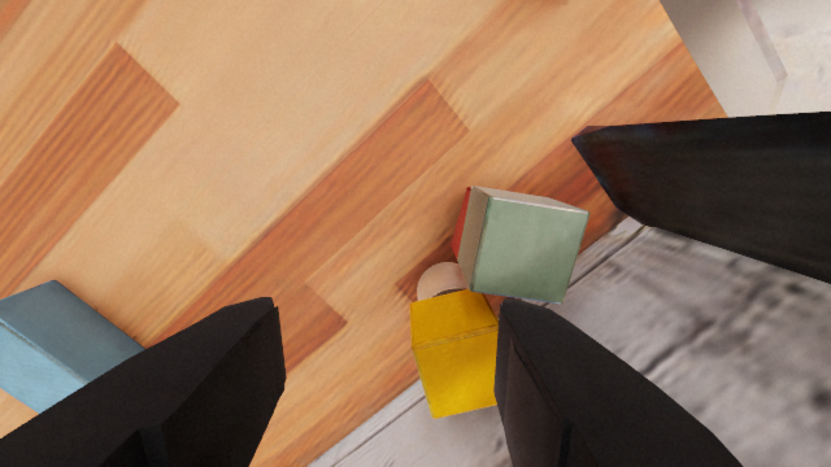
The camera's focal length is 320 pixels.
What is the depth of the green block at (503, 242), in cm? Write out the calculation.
Real size ≈ 3.7 cm
Endpoints: (462, 235), (576, 257)
Apparent size = sqrt((576 - 462)^2 + (257 - 235)^2) = 116 px
Distance = focal length * real size / apparent size = 320 * 3.7 / 116 = 10.2 cm
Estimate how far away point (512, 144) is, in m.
0.14
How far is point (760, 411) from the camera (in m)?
0.07
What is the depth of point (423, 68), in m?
0.13
